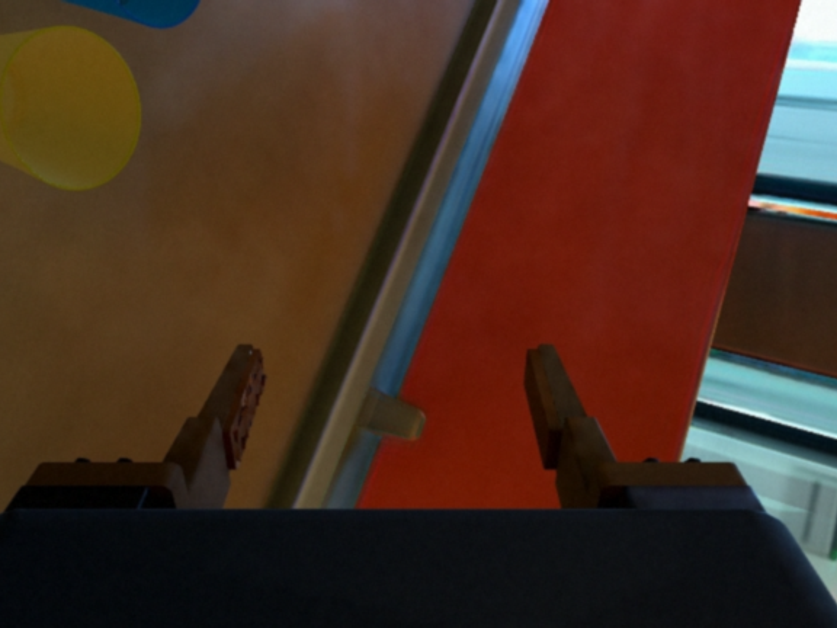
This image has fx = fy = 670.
What forward distance along the approach axis separates the fingertips from the yellow plastic cup at (28, 125), in centimeters? Format: JSON
Answer: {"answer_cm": 24.0}
Is the target, the yellow plastic cup at (28, 125), left or right of where the fingers are? Format: JSON
Answer: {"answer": "left"}
